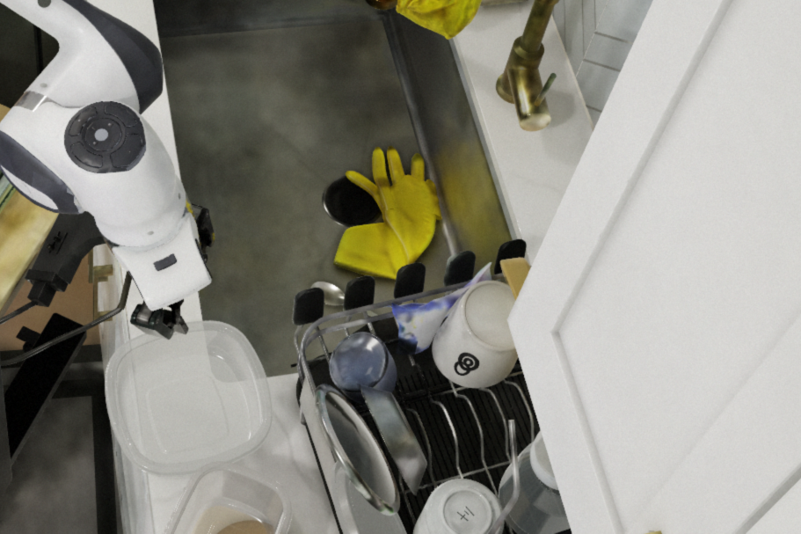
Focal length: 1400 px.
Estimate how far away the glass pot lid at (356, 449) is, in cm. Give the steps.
Actual size ≈ 14.6 cm
Opposite edges: (316, 388), (397, 511)
Apparent size = √((397 - 316)² + (511 - 388)²) = 147 px
Distance from the camera = focal length · actual size / apparent size = 1400 · 14.6 / 147 = 139.0 cm
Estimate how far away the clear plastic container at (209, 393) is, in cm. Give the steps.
Actual size ≈ 17.2 cm
Opposite edges: (110, 420), (266, 378)
Apparent size = √((266 - 110)² + (420 - 378)²) = 162 px
Distance from the camera = focal length · actual size / apparent size = 1400 · 17.2 / 162 = 148.6 cm
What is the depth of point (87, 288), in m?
2.657
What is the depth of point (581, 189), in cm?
104.0
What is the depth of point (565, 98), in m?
1.879
